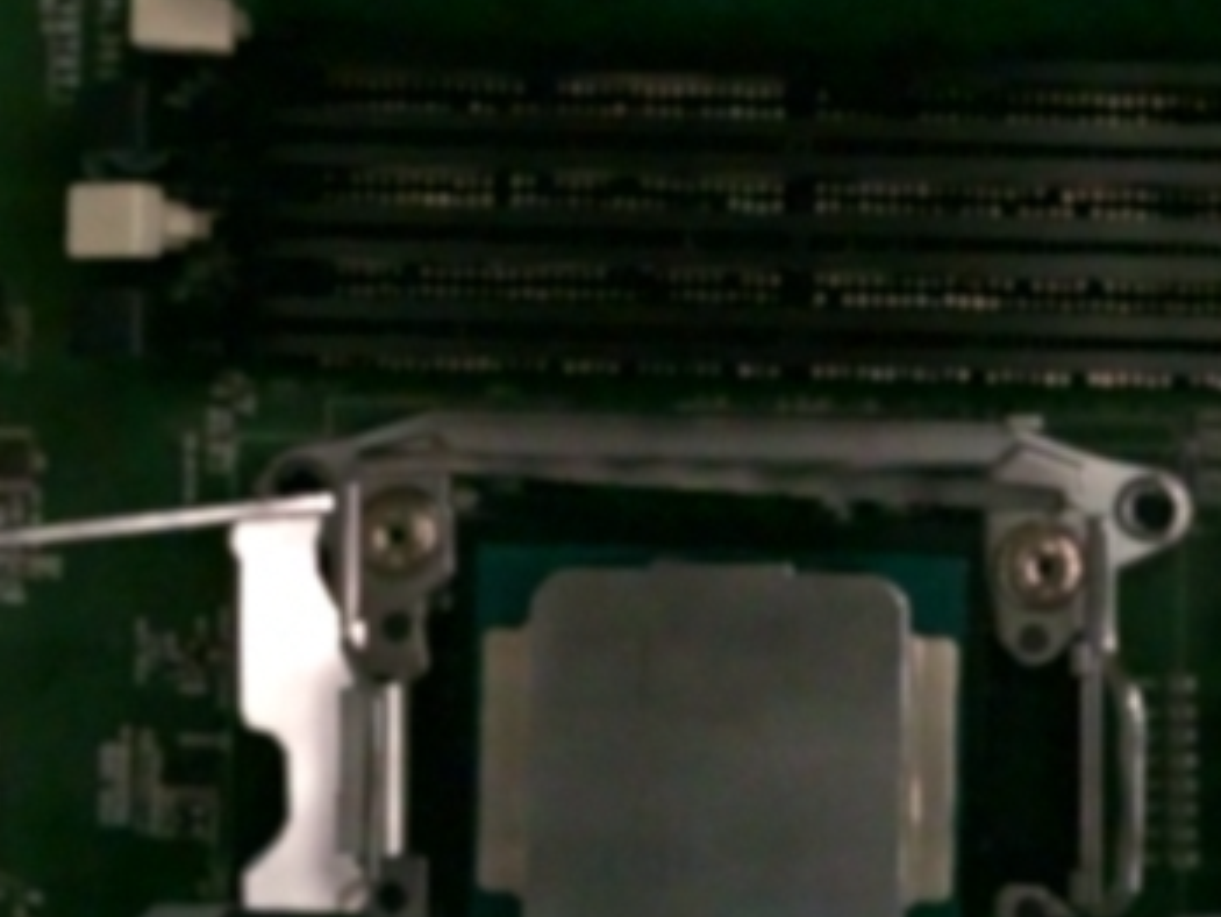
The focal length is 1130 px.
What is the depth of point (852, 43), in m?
0.122
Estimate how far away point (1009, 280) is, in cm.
12.8
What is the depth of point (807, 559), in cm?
12.4
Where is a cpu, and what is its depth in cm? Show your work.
Location: (786, 688)
Opposite edges: (475, 759), (959, 771)
Apparent size = sqrt((959 - 475)^2 + (771 - 759)^2) = 484 px
Real size ≈ 5.2 cm
Depth = focal length * real size / apparent size = 1130 * 5.2 / 484 = 12.1 cm
